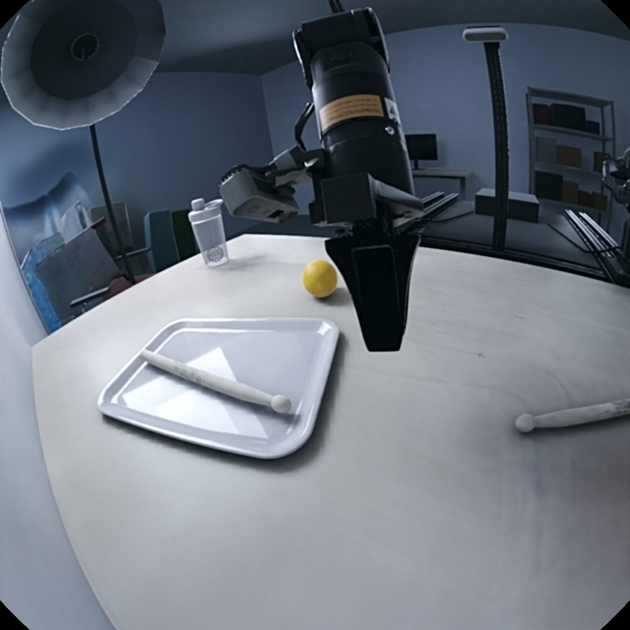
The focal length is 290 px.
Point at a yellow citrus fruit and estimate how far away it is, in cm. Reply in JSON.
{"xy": [318, 283], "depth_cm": 39.9}
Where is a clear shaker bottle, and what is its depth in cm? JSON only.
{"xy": [213, 237], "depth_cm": 60.8}
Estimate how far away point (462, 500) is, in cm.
15.0
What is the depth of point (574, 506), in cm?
11.3
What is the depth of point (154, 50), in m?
0.70
